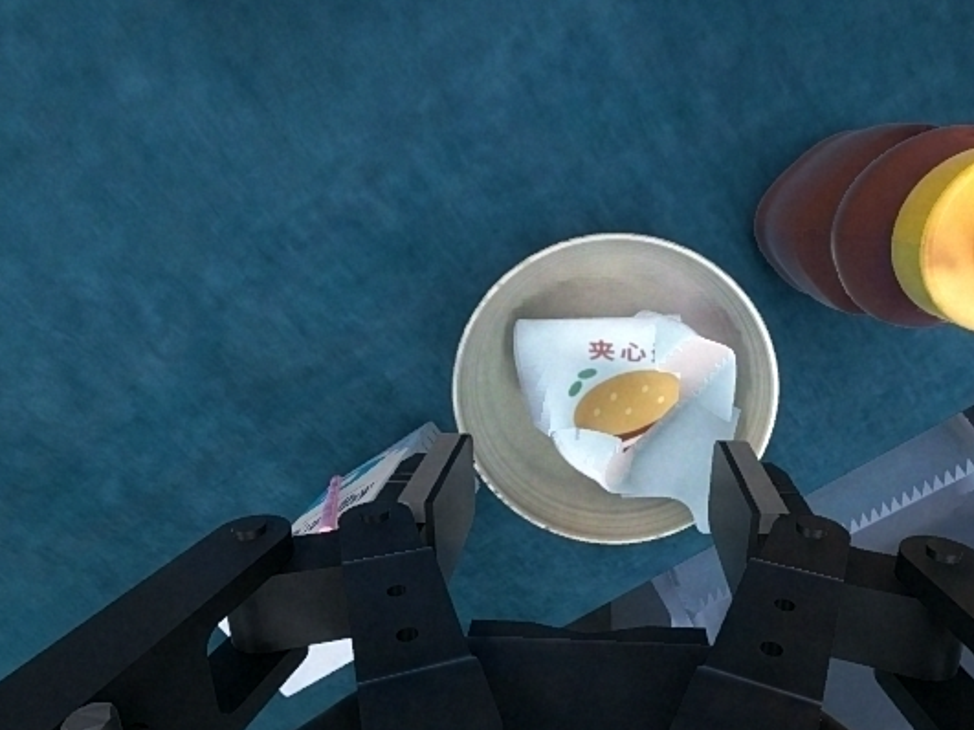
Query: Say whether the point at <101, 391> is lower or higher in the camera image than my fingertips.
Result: Higher.
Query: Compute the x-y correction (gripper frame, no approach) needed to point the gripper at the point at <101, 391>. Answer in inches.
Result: 9.0 inches to the left, then 1.2 inches down.
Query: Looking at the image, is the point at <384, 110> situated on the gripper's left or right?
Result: Left.
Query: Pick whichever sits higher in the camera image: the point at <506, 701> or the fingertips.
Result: The fingertips.
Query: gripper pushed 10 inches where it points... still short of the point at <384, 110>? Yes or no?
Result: No.
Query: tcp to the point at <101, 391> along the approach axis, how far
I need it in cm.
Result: 15.0 centimetres.
